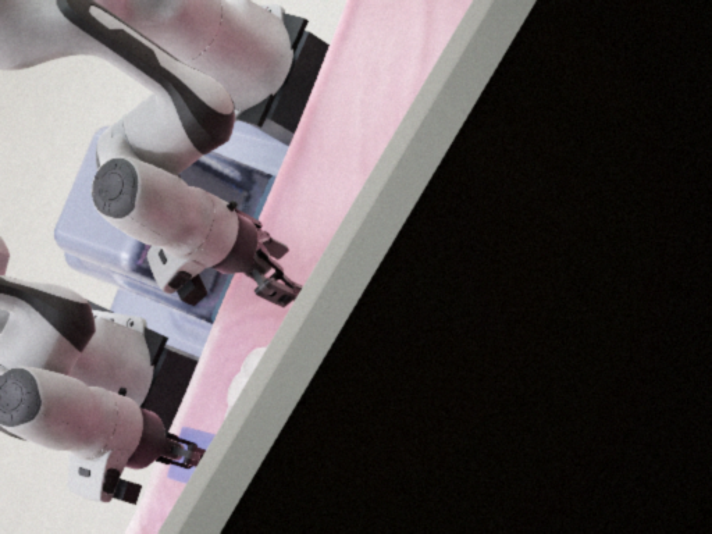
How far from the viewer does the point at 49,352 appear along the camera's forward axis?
79.45 inches

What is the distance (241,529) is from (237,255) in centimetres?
114.6

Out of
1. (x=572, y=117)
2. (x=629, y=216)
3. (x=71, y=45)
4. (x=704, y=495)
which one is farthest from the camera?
(x=71, y=45)

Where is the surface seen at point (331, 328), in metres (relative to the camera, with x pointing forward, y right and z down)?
(0.911, -0.013, 0.033)

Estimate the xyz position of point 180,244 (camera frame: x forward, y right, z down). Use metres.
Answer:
(2.010, -0.209, -0.027)

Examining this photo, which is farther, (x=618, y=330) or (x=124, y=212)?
(x=124, y=212)

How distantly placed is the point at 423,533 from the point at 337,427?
13.3cm

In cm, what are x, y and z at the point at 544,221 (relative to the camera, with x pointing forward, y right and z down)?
(99.6, 11.1, -2.7)

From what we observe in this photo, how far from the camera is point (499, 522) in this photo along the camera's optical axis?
1.101 metres

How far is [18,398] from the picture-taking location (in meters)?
1.940

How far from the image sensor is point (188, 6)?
7.522ft

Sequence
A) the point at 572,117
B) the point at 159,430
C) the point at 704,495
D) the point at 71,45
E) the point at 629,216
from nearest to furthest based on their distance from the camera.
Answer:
the point at 572,117
the point at 629,216
the point at 704,495
the point at 71,45
the point at 159,430

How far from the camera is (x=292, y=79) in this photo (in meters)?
2.445

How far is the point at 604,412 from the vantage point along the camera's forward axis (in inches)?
44.23

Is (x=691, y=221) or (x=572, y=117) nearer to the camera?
(x=572, y=117)

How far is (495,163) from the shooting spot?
3.106 ft

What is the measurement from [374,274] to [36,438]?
3.671ft

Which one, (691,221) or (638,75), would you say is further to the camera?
(691,221)

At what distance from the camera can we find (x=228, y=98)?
6.615 ft

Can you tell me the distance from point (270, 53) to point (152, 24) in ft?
0.683

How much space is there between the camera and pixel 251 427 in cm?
90.3

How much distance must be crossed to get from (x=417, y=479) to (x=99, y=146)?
110.4 centimetres

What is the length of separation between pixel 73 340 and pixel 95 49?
351mm
